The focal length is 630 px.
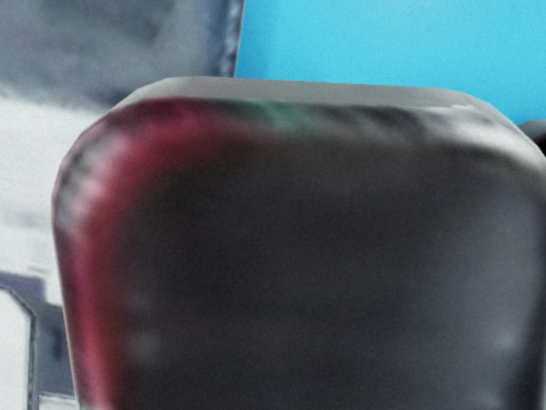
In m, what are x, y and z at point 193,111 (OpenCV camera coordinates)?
(-0.008, -0.009, 0.062)

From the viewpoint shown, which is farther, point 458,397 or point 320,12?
point 320,12

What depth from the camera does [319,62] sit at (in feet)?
0.42

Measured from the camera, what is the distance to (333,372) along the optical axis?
0.07m

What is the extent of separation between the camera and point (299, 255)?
6.5 cm

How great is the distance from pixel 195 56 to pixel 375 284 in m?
0.06

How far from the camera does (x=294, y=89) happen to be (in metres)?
0.07

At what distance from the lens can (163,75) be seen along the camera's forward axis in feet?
0.35

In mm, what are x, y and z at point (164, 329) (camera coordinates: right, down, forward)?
(-12, 14, 69)

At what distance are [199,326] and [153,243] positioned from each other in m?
0.01

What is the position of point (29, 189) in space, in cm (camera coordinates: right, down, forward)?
(-4.5, -0.3, 11.7)

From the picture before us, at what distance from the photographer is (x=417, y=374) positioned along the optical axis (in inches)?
2.76

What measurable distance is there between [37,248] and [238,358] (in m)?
0.07

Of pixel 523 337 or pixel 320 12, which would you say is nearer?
pixel 523 337

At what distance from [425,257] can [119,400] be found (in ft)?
0.13

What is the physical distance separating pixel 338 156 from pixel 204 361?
0.03 meters

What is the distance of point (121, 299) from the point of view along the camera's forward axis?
0.07m

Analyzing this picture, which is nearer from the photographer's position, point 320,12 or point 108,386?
point 108,386

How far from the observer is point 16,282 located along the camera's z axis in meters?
0.12

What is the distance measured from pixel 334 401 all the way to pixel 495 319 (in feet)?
0.07

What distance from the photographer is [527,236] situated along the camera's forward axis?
0.06 m
